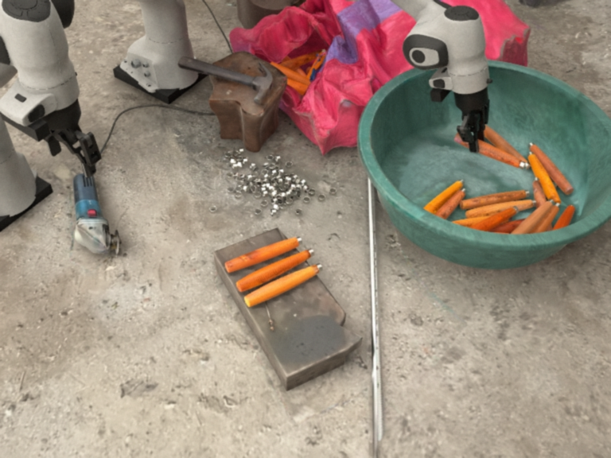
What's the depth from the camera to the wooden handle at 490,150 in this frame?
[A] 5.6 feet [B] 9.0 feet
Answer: A
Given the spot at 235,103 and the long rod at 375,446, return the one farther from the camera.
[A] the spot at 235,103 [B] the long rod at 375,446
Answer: A
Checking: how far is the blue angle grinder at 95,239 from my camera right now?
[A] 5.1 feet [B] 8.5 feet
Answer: A
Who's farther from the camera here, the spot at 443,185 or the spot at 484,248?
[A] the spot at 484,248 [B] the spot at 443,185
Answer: B
